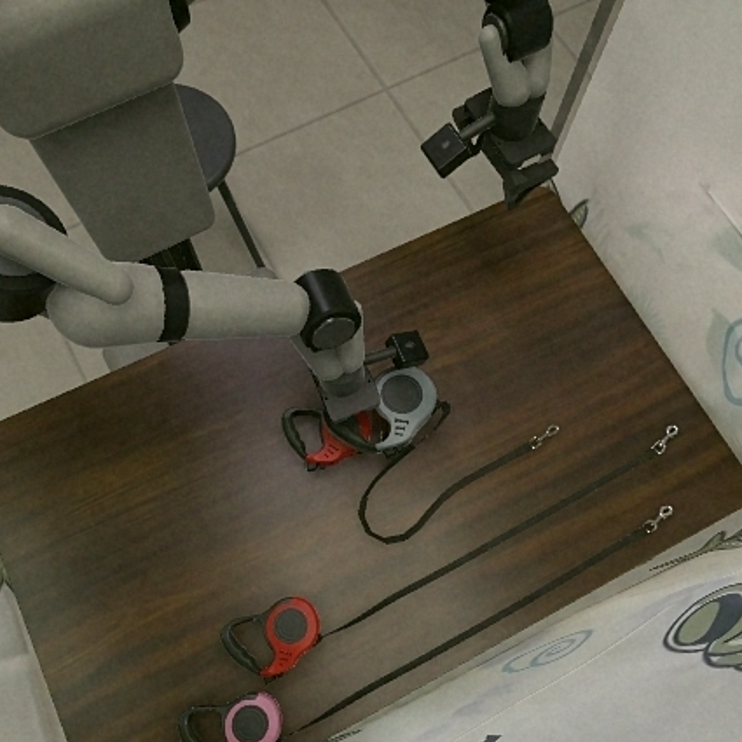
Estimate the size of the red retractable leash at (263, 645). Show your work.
Real size ≈ 11.9 cm
Opposite edges: (234, 660), (318, 618)
Size in the image = √((318 - 234)² + (660 - 618)²) = 94 px
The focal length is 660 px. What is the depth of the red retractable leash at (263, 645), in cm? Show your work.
Depth = focal length · real size / size in the image = 660 · 11.9 / 94 = 83.6 cm
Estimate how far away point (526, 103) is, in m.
0.707
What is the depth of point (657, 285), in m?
0.966
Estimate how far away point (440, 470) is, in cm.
95.2
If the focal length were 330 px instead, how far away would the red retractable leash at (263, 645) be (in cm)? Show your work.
Depth = focal length · real size / size in the image = 330 · 11.9 / 94 = 41.8 cm
